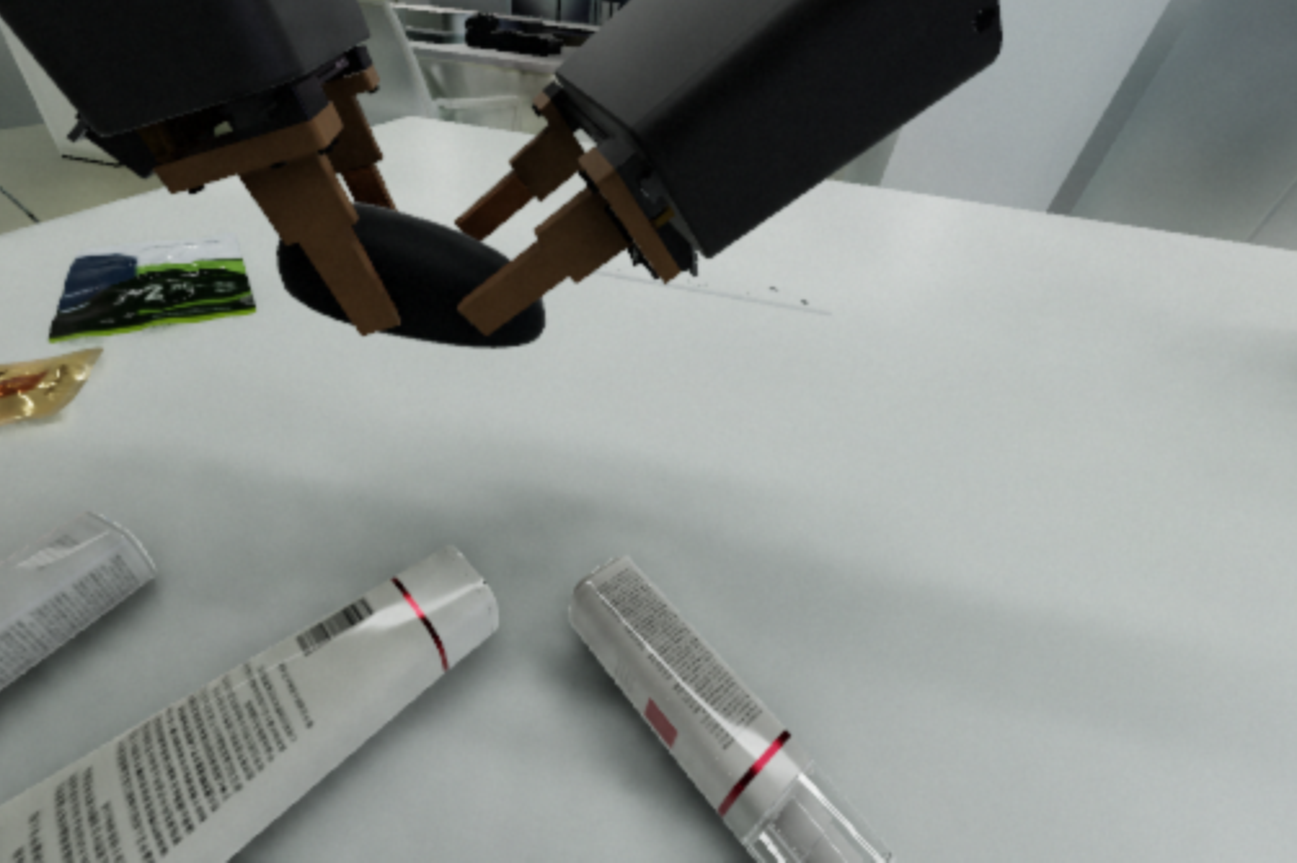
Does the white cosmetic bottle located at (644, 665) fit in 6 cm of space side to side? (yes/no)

Yes

